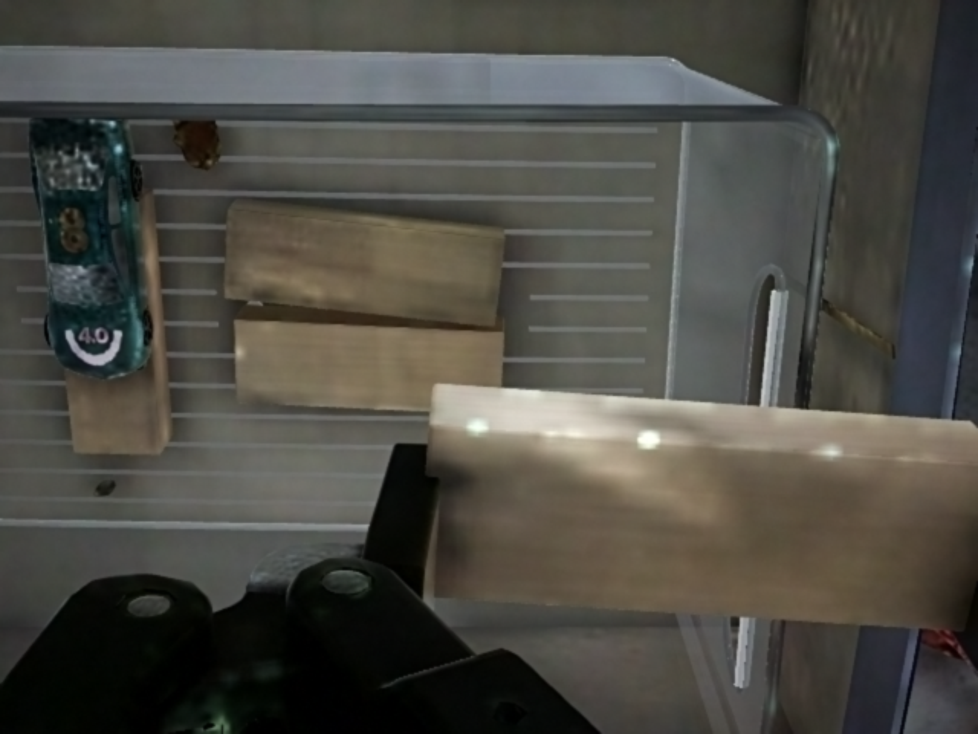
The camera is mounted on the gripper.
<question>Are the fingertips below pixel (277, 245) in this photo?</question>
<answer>yes</answer>
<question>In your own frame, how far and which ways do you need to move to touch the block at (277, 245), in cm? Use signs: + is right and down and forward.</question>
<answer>(-8.9, -0.5, +14.8)</answer>
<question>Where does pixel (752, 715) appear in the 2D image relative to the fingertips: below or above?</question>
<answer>below</answer>
